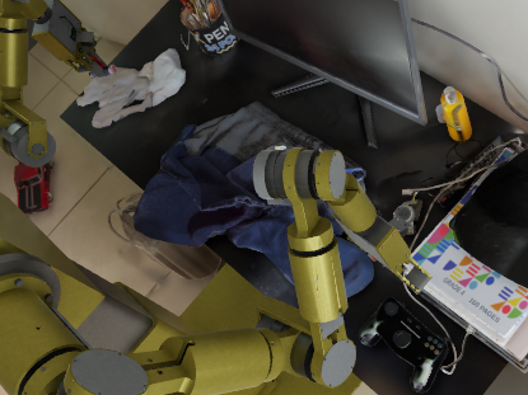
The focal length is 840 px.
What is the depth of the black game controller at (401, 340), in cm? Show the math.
Actual size ≈ 15.1 cm
Endpoints: (371, 316), (438, 370)
Size in the image = √((438 − 371)² + (370 − 316)²) = 86 px
Depth = focal length × actual size / size in the image = 840 × 15.1 / 86 = 147.5 cm
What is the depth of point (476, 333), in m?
1.426
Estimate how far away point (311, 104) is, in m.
1.748
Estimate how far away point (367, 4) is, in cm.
139.0
